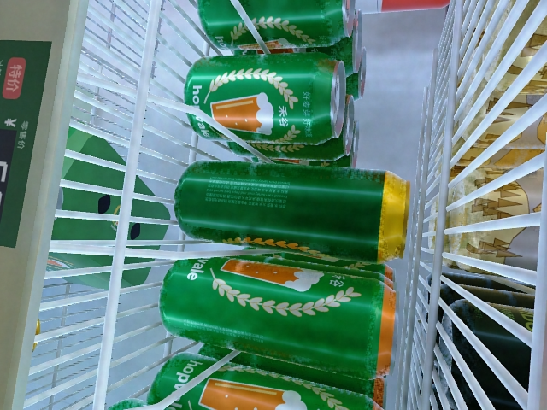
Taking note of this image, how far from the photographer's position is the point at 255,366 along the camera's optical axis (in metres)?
0.31

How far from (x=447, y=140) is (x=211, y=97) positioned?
0.17 meters

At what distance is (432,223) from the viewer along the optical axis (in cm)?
36.8

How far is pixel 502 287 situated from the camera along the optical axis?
32.1 centimetres

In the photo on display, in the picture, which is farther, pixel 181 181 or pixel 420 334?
pixel 420 334

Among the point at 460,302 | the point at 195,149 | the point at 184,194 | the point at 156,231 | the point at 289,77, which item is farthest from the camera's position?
the point at 156,231

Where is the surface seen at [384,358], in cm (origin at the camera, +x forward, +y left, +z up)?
(21.9, -6.6, -9.2)

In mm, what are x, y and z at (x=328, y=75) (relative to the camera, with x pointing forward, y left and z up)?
(242, -37, 86)

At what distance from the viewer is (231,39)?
28.9 centimetres

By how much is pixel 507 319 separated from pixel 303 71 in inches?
7.38

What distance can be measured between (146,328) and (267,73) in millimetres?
199

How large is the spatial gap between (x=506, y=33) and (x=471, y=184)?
88 mm

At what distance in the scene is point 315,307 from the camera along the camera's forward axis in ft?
0.76

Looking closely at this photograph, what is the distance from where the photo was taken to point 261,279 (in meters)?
0.25

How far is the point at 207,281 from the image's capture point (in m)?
0.26

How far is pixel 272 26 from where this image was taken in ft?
0.88

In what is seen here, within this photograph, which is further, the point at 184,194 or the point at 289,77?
the point at 184,194
